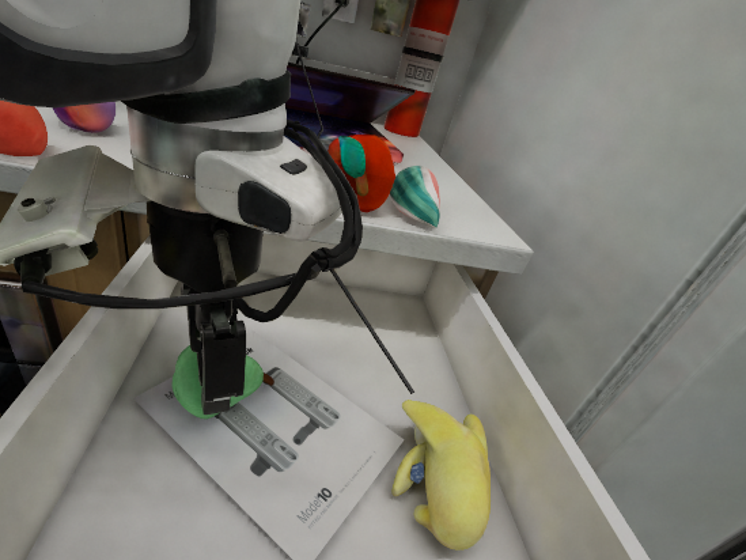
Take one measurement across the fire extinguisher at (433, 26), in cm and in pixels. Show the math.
Real size ≈ 8.1 cm
Endpoints: (410, 21), (451, 30)
Size in the image = sqrt((451 - 410)^2 + (30 - 21)^2) = 42 px
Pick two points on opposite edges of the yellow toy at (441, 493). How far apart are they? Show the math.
Real size ≈ 9.7 cm
Endpoints: (436, 539), (451, 416)
Size in the image = sqrt((451 - 436)^2 + (539 - 416)^2) = 124 px
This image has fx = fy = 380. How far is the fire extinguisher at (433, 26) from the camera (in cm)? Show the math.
Distance = focal length * real size / size in the image = 380 * 8.1 / 42 = 73.3 cm
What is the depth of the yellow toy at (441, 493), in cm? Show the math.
Distance = focal length * real size / size in the image = 380 * 9.7 / 124 = 29.7 cm
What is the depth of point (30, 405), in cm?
23.5
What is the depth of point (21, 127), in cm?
35.0
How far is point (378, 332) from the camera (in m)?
0.517
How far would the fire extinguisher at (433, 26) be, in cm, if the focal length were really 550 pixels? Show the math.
Distance = focal length * real size / size in the image = 550 * 8.1 / 42 = 106.1 cm
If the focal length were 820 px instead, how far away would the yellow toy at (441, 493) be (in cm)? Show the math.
Distance = focal length * real size / size in the image = 820 * 9.7 / 124 = 64.1 cm
